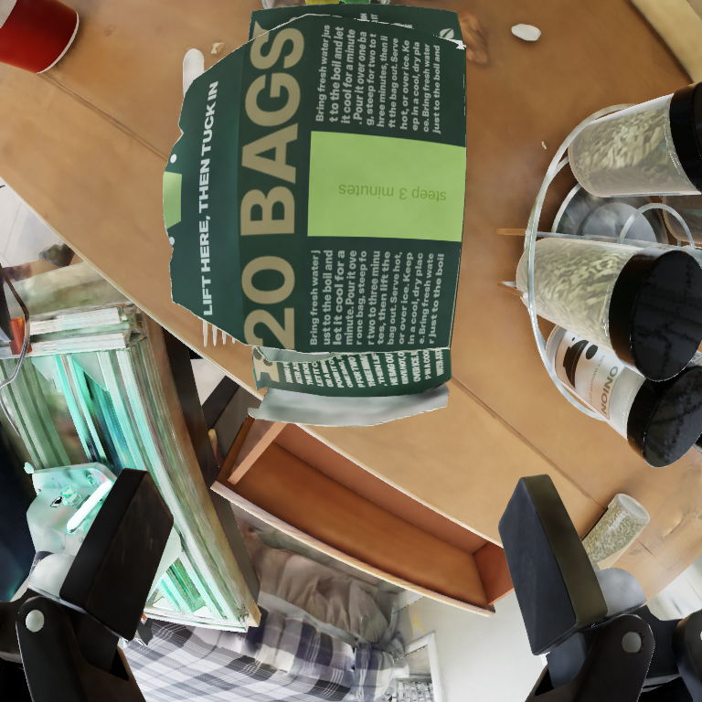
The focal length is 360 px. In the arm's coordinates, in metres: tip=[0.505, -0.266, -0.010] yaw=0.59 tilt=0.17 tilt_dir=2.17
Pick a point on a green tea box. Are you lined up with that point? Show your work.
Green tea box: at (353, 148)
Spot straight below the gripper: (341, 360)
Offset right in the image ≈ 0.004 m
Offset up in the image ≈ 0.080 m
Image right, in the arm's axes = (cos(yaw), sin(yaw)) = (cos(0.59), sin(0.59)) = (0.831, 0.556)
Image up, in the arm's axes = (-sin(yaw), cos(yaw)) = (-0.556, 0.831)
Move = offset right × image right + offset up × image up = 0.004 × (0.831, 0.556) + 0.080 × (-0.556, 0.831) = (-0.041, 0.069) m
Target = tip + move = (0.505, -0.266) + (-0.041, 0.069) = (0.464, -0.197) m
Length of the move = √((-0.041)² + 0.069²) = 0.080 m
Lined up (within 0.02 m)? 0.080 ≥ 0.02, so no
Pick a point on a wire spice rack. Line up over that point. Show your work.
Wire spice rack: at (638, 222)
Spot straight below the gripper: (341, 360)
Offset right in the image ≈ 0.182 m
Offset up in the image ≈ 0.077 m
Image right, in the arm's axes = (cos(yaw), sin(yaw)) = (cos(0.59), sin(0.59)) = (0.831, 0.556)
Image up, in the arm's axes = (-sin(yaw), cos(yaw)) = (-0.556, 0.831)
Move = offset right × image right + offset up × image up = 0.182 × (0.831, 0.556) + 0.077 × (-0.556, 0.831) = (0.108, 0.165) m
Target = tip + move = (0.505, -0.266) + (0.108, 0.165) = (0.613, -0.101) m
Length of the move = √(0.108² + 0.165²) = 0.197 m
Lined up to begin with (within 0.02 m)? 0.197 ≥ 0.02, so no
